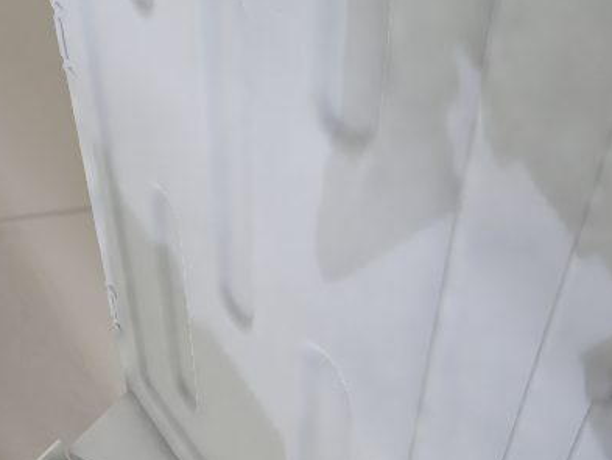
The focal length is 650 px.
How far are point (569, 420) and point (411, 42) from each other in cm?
7.9

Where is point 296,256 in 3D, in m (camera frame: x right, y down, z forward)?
(-0.002, 0.008, 0.196)

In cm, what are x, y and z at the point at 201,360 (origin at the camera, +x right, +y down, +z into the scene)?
(-4.6, 5.9, 30.8)

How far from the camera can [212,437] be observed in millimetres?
337

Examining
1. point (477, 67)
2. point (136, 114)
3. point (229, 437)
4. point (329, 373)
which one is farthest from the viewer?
point (229, 437)

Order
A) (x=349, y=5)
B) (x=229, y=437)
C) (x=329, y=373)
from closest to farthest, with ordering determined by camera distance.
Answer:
(x=349, y=5) < (x=329, y=373) < (x=229, y=437)

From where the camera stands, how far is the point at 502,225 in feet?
0.386

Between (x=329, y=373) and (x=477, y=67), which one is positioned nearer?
(x=477, y=67)

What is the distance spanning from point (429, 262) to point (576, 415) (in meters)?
0.045

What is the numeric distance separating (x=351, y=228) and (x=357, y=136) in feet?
0.081

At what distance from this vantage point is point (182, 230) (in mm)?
269

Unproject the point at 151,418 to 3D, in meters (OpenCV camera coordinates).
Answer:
(-0.093, 0.115, 0.421)

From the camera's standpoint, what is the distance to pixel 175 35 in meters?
0.212

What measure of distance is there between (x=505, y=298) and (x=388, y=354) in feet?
0.181

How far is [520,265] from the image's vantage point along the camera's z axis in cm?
11.7

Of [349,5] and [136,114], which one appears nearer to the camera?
[349,5]

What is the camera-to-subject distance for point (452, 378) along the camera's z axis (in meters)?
0.147

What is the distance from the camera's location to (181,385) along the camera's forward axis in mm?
359

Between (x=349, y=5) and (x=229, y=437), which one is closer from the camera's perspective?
(x=349, y=5)

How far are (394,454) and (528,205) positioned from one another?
0.105 meters

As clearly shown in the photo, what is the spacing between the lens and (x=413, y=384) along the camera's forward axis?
16.8 centimetres

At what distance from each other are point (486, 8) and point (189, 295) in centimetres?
21.1

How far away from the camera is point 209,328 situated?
284 mm
